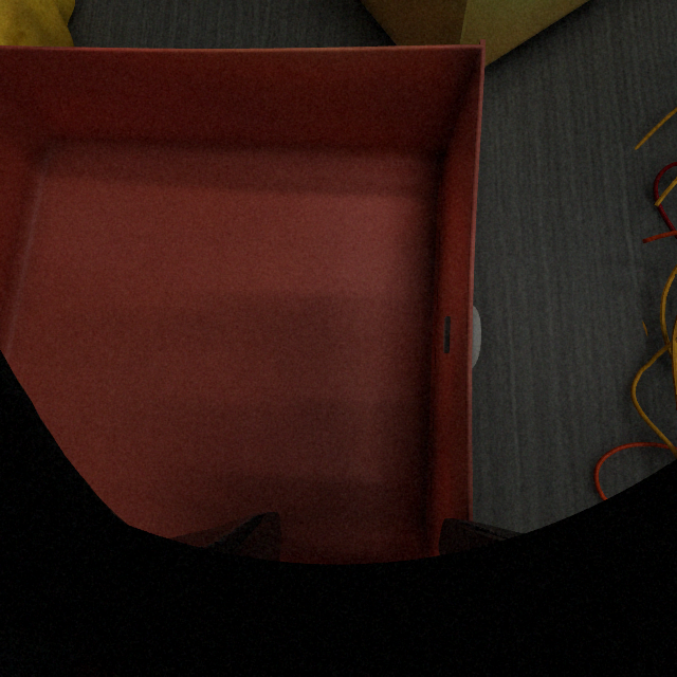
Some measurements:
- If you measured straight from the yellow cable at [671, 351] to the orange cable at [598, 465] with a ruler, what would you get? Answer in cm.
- Around 5.3 cm, point to point.
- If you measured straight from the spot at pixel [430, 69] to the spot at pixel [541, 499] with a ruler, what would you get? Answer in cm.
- Around 17.1 cm, point to point.
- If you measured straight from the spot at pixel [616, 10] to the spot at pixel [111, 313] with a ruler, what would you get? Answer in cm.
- Around 28.2 cm, point to point.
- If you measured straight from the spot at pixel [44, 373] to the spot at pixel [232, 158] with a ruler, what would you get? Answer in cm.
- Around 13.1 cm, point to point.
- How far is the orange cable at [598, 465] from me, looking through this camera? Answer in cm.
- Depth: 17.8 cm.
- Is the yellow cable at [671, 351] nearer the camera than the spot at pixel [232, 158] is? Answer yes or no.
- yes
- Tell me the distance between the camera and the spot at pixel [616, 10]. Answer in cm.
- 21.5 cm from the camera.
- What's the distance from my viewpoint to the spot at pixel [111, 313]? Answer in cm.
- 20.2 cm.
